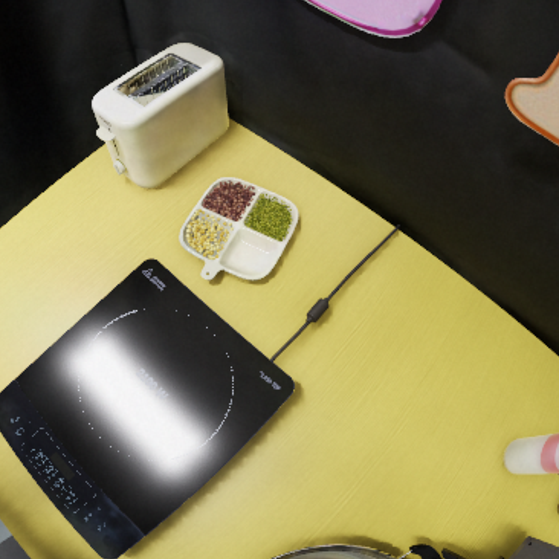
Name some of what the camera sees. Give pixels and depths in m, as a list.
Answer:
- bottle (539, 460): 0.433 m
- white toaster (165, 96): 0.539 m
- black induction cooktop (194, 397): 0.484 m
- white divided dish (255, 261): 0.624 m

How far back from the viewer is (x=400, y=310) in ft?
2.01

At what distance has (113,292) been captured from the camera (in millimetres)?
528

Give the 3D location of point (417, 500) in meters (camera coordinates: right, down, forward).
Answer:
(0.212, 0.329, 0.498)

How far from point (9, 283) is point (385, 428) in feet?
2.15

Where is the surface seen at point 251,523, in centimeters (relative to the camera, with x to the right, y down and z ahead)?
(-2.4, 33.9, 47.3)

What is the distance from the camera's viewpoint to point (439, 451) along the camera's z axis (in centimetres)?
52.9

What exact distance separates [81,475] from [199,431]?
0.556 ft

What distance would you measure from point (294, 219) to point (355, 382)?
27.9cm

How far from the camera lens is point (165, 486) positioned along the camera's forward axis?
0.43 meters

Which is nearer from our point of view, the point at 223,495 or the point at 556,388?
the point at 223,495

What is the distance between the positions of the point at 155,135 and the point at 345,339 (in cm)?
43.5

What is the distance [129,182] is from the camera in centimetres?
66.9

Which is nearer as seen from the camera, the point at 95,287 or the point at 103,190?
the point at 95,287

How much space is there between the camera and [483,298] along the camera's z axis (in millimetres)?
632

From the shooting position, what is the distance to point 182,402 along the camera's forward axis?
1.575 ft

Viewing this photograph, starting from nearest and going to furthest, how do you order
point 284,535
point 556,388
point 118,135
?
point 284,535 < point 118,135 < point 556,388

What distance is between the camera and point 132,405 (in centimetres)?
47.0
